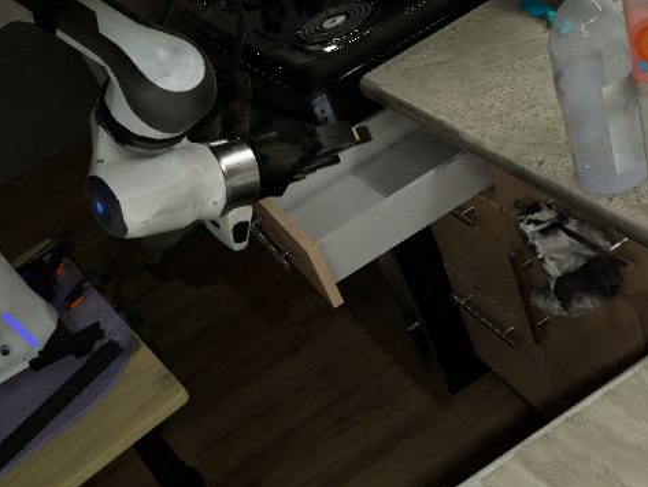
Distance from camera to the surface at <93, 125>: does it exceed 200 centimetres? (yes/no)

no

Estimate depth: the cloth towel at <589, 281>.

101.7 centimetres

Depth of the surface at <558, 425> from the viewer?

69.4 centimetres

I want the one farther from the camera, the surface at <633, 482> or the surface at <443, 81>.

the surface at <443, 81>

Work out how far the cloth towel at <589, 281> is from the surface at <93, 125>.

65.4 centimetres

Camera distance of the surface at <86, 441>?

98.7 centimetres

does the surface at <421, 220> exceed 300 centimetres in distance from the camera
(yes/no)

no

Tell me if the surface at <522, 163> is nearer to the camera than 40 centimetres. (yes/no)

no

